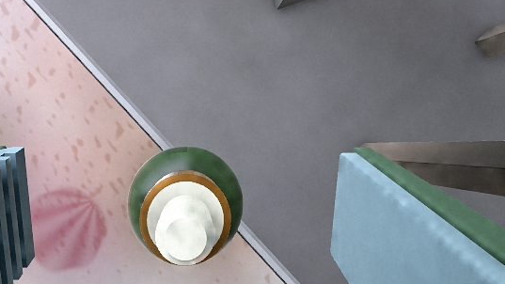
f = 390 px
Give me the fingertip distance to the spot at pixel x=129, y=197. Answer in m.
0.027 m

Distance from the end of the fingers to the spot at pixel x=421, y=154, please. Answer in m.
0.437 m

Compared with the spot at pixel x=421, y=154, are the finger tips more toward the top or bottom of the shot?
bottom

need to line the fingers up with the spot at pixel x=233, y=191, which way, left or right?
right

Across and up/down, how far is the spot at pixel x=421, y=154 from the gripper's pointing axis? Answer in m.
0.257 m to the right; 0.102 m down

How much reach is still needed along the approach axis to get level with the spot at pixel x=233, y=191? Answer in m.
0.020 m

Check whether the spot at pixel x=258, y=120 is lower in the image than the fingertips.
no

